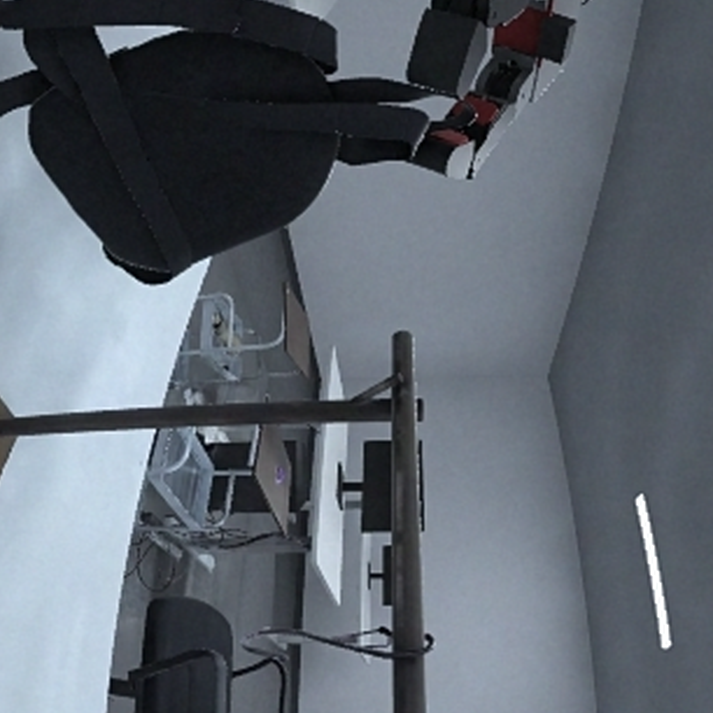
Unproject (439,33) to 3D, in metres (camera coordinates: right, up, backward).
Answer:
(0.047, 0.215, -0.301)

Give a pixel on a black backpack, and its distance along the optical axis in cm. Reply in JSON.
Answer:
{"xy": [241, 173], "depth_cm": 37.6}

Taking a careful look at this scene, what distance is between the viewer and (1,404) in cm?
40.2

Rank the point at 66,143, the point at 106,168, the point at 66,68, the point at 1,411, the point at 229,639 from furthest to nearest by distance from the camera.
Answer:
the point at 229,639 → the point at 1,411 → the point at 106,168 → the point at 66,143 → the point at 66,68

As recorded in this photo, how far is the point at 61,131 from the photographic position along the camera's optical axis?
329mm

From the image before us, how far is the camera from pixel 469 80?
1.061ft

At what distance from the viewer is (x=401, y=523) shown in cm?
25.7

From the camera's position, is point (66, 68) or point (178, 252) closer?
point (66, 68)

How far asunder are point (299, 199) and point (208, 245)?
0.092 metres

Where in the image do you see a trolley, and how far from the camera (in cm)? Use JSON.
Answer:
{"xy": [171, 460], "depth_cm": 164.8}

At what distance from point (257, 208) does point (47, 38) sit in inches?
8.40

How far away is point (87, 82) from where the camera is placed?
293 mm

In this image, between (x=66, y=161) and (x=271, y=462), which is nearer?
(x=66, y=161)

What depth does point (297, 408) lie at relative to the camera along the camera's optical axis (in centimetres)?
34.6

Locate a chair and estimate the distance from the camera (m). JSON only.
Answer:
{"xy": [194, 681], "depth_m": 1.140}

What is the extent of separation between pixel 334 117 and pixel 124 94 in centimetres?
14.5

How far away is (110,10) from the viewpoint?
24.4cm

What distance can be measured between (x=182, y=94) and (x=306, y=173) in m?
0.113

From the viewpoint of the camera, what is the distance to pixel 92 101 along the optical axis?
0.305m

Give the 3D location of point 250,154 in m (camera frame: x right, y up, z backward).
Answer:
(-0.078, 0.149, -0.364)
